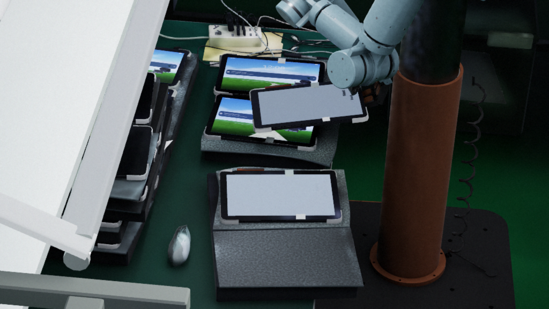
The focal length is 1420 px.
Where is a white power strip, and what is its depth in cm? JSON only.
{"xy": [215, 36], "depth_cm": 342.2}
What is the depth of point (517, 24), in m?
4.29
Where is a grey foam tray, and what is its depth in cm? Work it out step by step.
Location: (230, 150)
Edges: (204, 154), (336, 146)
Size in pixels = sqrt((336 - 204)^2 + (154 - 146)^2) = 132 px
Real size: about 28.4 cm
Depth = focal length * real size / size in pixels = 1420 * 28.4 / 132 = 305.5 cm
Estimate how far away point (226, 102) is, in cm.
314.9
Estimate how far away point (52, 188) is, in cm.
232.2
